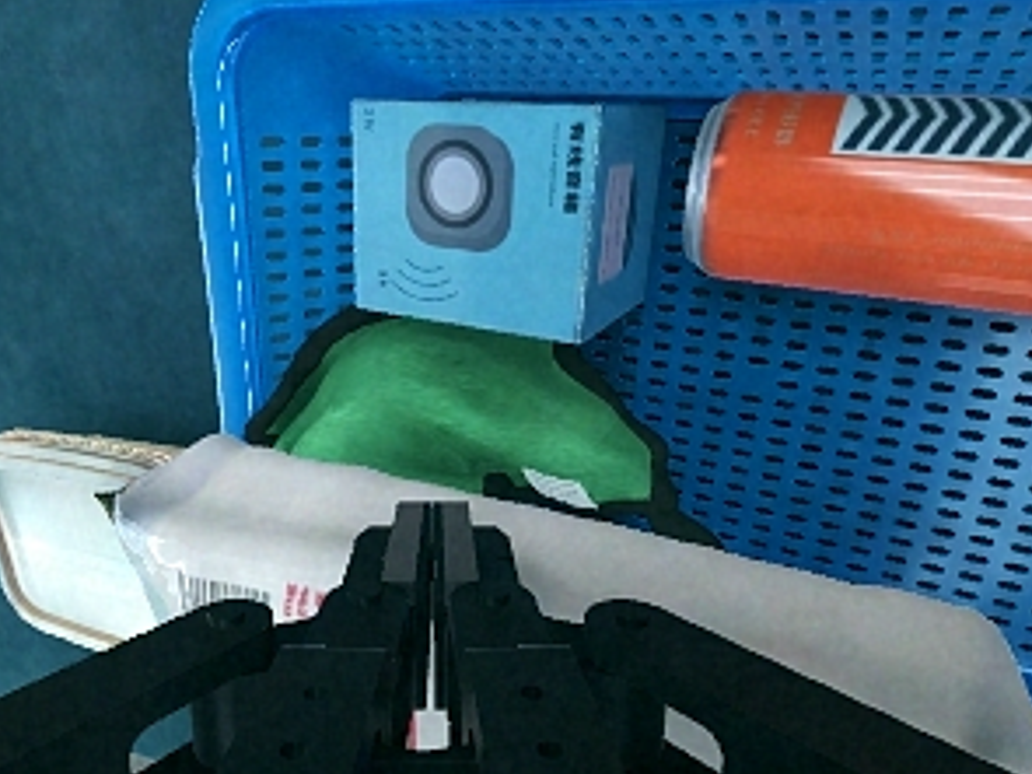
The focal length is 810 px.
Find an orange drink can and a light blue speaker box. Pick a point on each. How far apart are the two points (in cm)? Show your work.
Orange drink can: pixel (816, 208), depth ≈ 22.6 cm
Light blue speaker box: pixel (512, 197), depth ≈ 25.2 cm
Offset in the image plane ≈ 8.3 cm
Depth offset = 25.2 - 22.6 = 2.6 cm
Distance = sqrt(offset in the image plane^2 + depth offset^2) = sqrt(8.3^2 + 2.6^2) = 8.7 cm
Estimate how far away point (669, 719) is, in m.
0.136
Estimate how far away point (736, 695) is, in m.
0.091
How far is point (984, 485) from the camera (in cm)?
28.0
